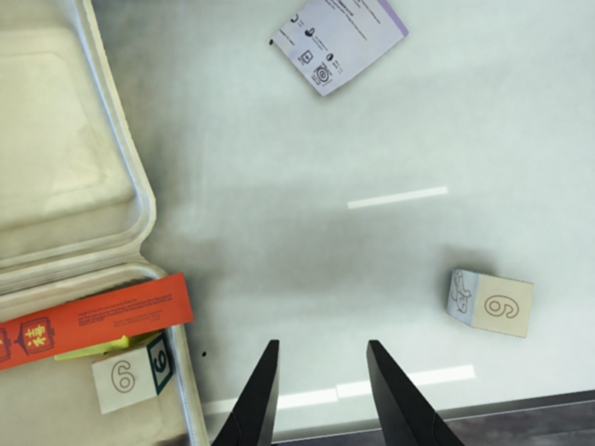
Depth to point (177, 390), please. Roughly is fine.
0.19 meters
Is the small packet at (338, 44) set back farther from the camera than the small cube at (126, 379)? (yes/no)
Yes
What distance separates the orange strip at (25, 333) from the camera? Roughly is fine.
0.16 meters
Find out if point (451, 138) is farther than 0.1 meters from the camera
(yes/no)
Yes
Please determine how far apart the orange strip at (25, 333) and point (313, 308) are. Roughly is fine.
0.17 meters
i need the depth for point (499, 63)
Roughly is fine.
0.19 meters
